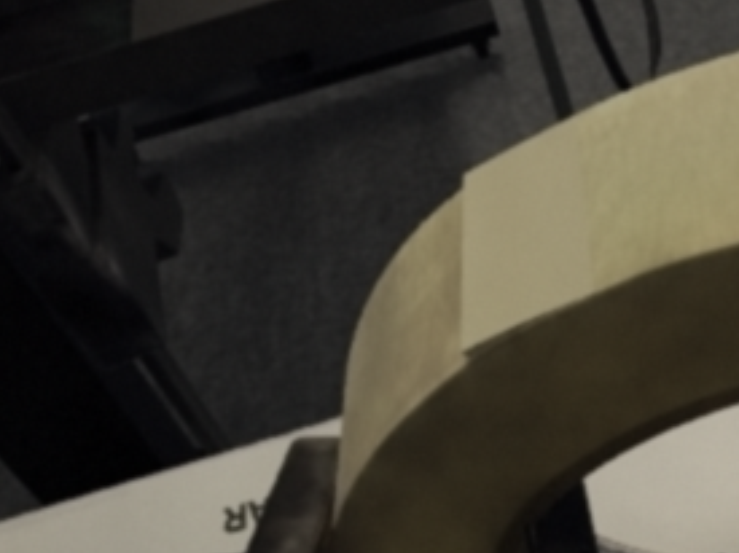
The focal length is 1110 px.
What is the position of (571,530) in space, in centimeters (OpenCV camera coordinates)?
(2.1, 2.6, 11.1)

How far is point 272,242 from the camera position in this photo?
4.772 feet

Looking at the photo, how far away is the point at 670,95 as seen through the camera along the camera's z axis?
98 mm

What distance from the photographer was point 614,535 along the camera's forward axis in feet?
0.652

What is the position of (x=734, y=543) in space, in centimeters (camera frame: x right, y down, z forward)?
(6.4, 4.7, 19.0)

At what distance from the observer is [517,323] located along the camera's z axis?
92 millimetres

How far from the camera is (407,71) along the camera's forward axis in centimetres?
162.5

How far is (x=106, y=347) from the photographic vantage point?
369mm

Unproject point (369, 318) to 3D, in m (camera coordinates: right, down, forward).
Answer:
(0.000, 0.004, 0.122)

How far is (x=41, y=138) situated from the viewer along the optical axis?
349 millimetres

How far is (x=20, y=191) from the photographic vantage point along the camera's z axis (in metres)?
0.328

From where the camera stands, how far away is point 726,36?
1448 millimetres
